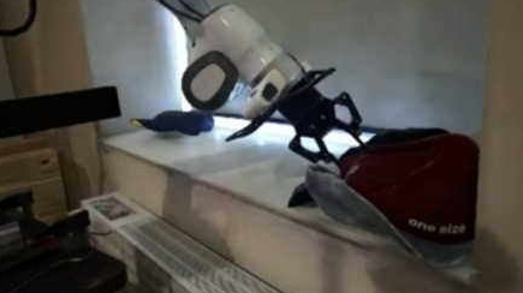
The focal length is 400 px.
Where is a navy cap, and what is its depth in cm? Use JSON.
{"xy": [191, 119], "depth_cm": 135.6}
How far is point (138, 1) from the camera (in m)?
1.42
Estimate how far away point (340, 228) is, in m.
0.58
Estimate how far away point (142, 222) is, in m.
1.09
